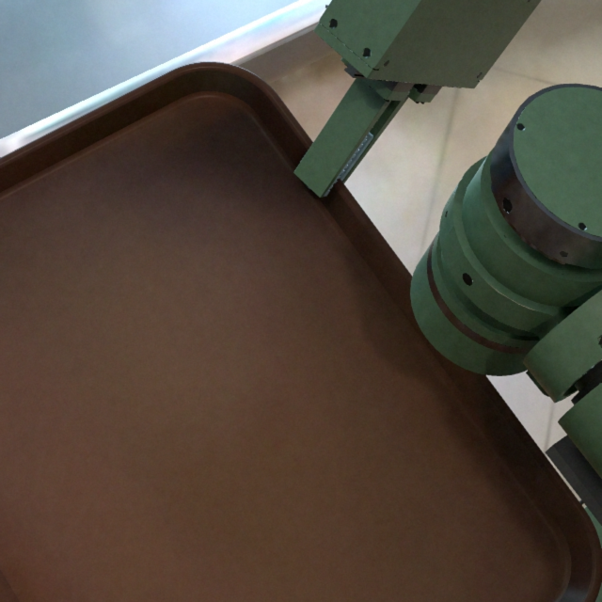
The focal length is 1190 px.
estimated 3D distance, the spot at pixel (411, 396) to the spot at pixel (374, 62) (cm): 20
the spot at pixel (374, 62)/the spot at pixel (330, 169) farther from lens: spot at pixel (330, 169)
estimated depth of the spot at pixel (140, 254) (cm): 71
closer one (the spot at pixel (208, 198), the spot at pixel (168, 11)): spot at pixel (208, 198)
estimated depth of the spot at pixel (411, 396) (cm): 70
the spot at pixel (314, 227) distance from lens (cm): 73
